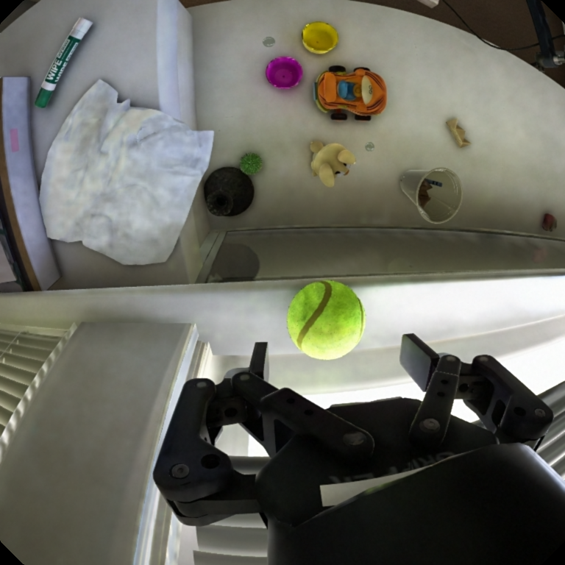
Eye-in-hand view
Determine whether point [392, 298] is within 7 inches of the end-effector fingertips. Return a boolean. Answer: True
Determine whether the black round-based holder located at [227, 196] is within 7 inches of the end-effector fingertips. Return a boolean. Answer: False
Determine whether the yellow bunny toy located at [333, 154] is within 17 inches of the end-effector fingertips. Return a boolean. Answer: True
Determine whether point [37, 173] is within 11 inches of the end-effector fingertips. Return a boolean. Answer: False
Determine whether the white crumpled tissue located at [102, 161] is within 6 inches of the end-effector fingertips. Return a boolean. Answer: False
Determine whether the orange toy car located at [348, 92] is within 7 inches of the end-effector fingertips. Return a boolean. Answer: False
sideways and vertical correction to aim the gripper at the clear plastic cup located at [441, 202]? Answer: Right: 10.0 inches / up: 5.2 inches.
Is point [303, 92] at a distance of less than 40 inches from the tips of the gripper fingers? Return a boolean. Answer: True
